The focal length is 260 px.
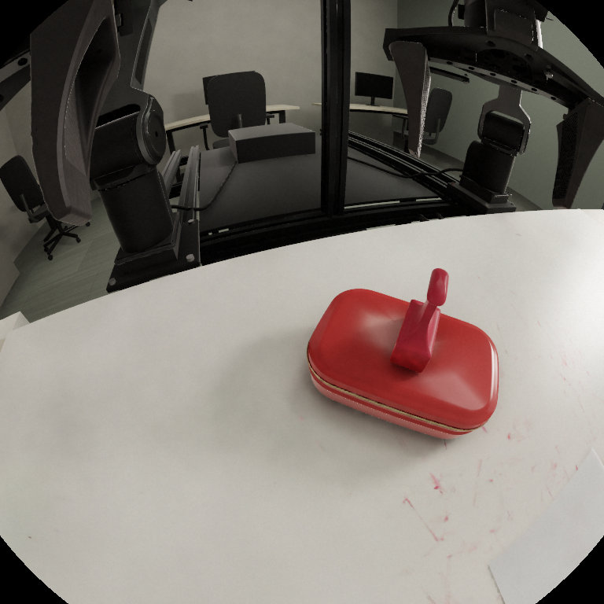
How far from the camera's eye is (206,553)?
9.6cm

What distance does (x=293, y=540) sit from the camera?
0.347ft

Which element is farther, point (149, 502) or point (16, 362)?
point (16, 362)

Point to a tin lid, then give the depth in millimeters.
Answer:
(355, 367), 146 millimeters

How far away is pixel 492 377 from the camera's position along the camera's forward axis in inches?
5.28

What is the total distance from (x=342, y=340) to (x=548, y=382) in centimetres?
20.7

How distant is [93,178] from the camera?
0.195 meters

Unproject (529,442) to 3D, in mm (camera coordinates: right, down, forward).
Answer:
(174, 108, 127)

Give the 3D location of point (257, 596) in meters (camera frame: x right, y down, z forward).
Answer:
(-0.025, 0.164, 0.078)

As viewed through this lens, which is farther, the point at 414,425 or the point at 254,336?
the point at 254,336

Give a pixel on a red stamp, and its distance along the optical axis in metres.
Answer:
(409, 340), 0.134 metres

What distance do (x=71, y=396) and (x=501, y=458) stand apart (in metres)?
0.350

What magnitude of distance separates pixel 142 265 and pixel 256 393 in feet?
0.685

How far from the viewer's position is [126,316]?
226 millimetres

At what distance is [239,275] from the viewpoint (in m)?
0.263

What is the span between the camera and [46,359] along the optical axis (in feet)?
0.604

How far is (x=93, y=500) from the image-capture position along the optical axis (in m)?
0.105

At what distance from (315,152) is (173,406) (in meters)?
0.760
